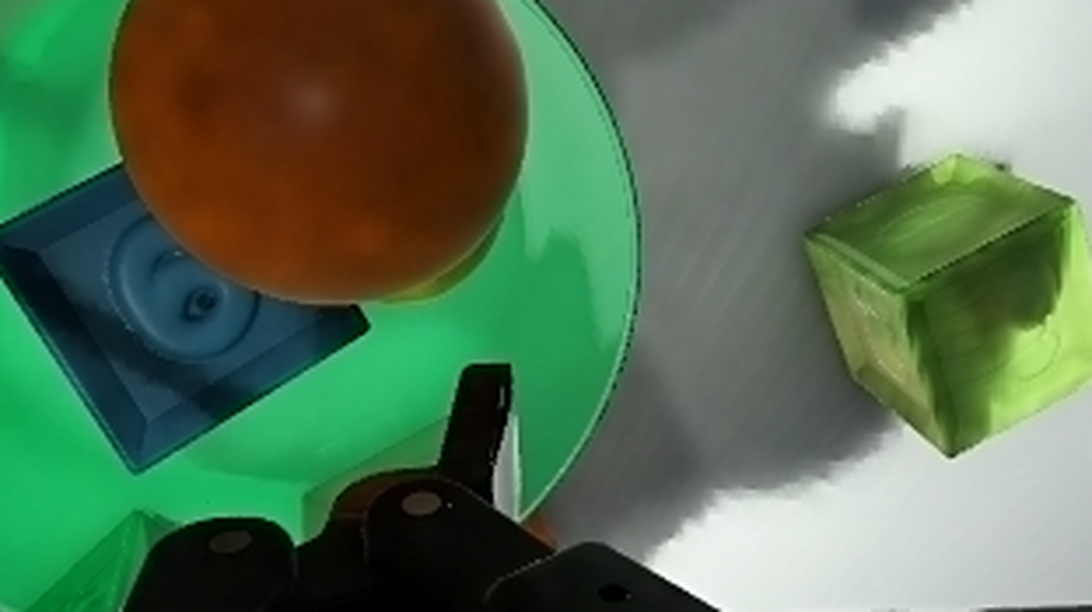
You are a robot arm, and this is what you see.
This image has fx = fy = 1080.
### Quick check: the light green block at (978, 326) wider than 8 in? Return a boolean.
false

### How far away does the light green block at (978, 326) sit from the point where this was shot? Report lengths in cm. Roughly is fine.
28 cm

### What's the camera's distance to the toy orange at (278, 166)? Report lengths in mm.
157 mm

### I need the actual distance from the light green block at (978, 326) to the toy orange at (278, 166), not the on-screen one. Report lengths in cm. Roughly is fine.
20 cm

